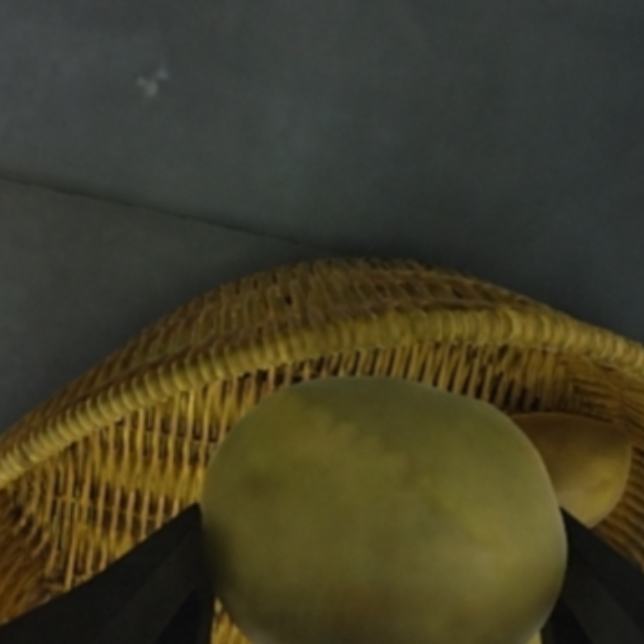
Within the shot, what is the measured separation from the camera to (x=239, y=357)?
0.461 ft

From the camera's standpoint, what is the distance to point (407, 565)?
7.5cm

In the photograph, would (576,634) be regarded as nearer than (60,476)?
Yes

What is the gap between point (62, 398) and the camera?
0.581ft

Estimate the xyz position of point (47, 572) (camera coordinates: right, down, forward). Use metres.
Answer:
(-0.106, 0.095, 0.250)

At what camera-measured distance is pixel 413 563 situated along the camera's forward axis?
0.075 meters

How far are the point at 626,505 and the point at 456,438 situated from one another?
0.577 ft

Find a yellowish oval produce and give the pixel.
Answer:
(378,599)

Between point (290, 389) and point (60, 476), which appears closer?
point (290, 389)

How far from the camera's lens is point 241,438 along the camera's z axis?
98 mm

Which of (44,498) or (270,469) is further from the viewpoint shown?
(44,498)

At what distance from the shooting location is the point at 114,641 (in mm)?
72

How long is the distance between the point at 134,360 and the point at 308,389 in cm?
8.6

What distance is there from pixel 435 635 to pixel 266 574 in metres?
0.023

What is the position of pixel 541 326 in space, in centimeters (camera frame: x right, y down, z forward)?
(4.5, 0.1, 14.1)

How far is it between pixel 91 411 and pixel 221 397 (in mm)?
89

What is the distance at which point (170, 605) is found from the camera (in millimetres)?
91

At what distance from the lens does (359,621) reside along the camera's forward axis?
80mm
